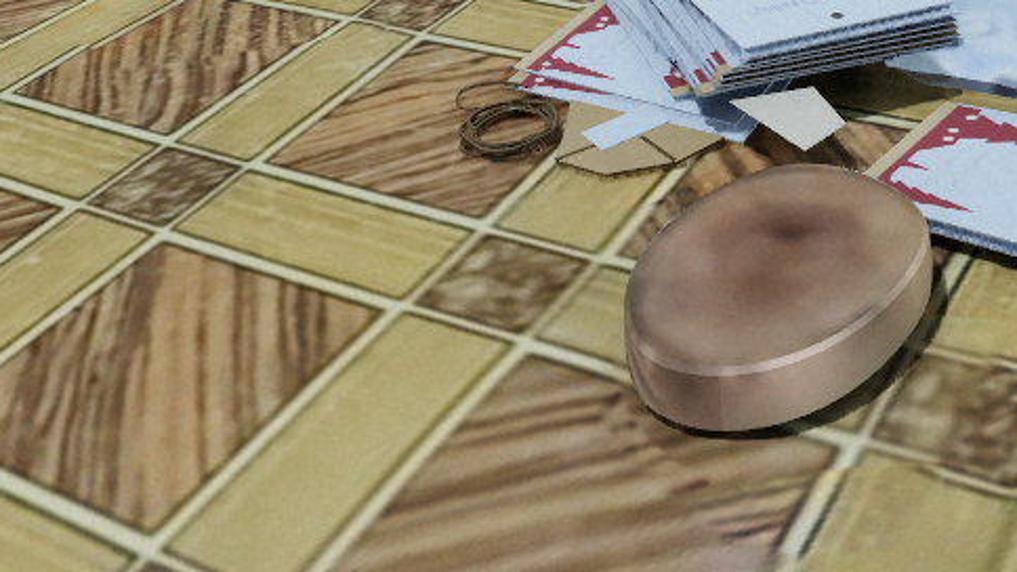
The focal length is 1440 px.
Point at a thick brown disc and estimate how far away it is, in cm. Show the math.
Pixel: (793, 310)
Opposite edges: (628, 368), (926, 219)
Size in the image = √((926 - 628)² + (368 - 219)²) = 333 px
Physical size ≈ 8.3 cm
Distance = focal length · physical size / size in the image = 1440 · 8.3 / 333 = 35.9 cm
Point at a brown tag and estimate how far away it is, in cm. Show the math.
Pixel: (599, 150)
Opposite edges: (563, 136), (716, 144)
Size in the image = √((716 - 563)² + (144 - 136)²) = 153 px
Physical size ≈ 4.8 cm
Distance = focal length · physical size / size in the image = 1440 · 4.8 / 153 = 45.2 cm
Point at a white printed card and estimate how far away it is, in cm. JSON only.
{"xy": [587, 49], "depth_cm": 48.4}
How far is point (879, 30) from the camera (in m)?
0.421
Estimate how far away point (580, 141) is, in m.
0.434
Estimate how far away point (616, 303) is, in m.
0.367
